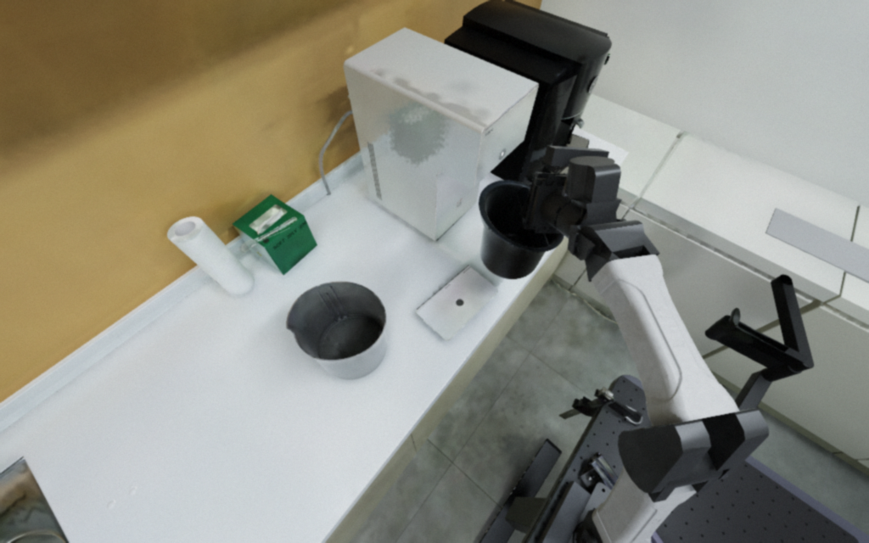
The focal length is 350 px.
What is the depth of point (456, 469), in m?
1.387
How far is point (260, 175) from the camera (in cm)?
82.9
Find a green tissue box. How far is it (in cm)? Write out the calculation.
Pixel: (288, 231)
Edges: (250, 209), (297, 262)
Apparent size = √((297 - 250)² + (262 - 209)²) = 71 px
Real size ≈ 16.0 cm
Depth = focal length × real size / apparent size = 350 × 16.0 / 71 = 78.9 cm
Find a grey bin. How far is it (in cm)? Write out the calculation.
Pixel: (338, 323)
Edges: (307, 290), (380, 363)
Apparent size = √((380 - 307)² + (363 - 290)²) = 103 px
Real size ≈ 20.7 cm
Depth = focal length × real size / apparent size = 350 × 20.7 / 103 = 70.3 cm
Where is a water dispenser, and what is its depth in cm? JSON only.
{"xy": [414, 108], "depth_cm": 62.0}
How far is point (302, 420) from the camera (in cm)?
68.1
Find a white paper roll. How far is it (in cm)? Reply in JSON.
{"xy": [189, 235], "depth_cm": 64.1}
